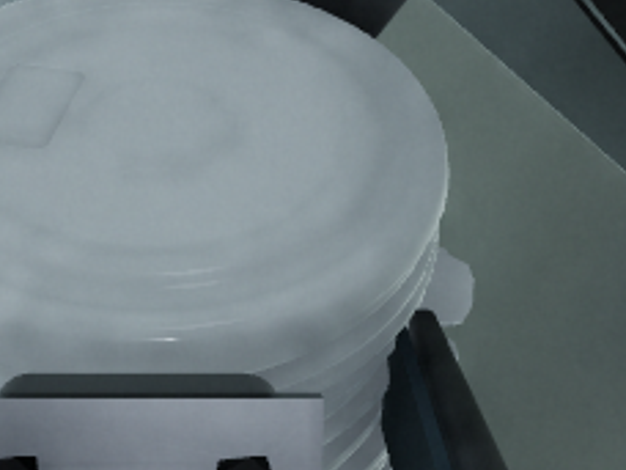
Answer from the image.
The spot at pixel (94, 116): less than 29 cm from camera?
Answer:
yes
Does the spot at pixel (210, 303) lie beyond 30 cm of the camera?
Answer:
no
The spot at pixel (4, 12) is how far from the spot at pixel (210, 303)?
Answer:
8.0 cm
How far does the camera sit from the spot at pixel (426, 221)?
Answer:
16.9 cm
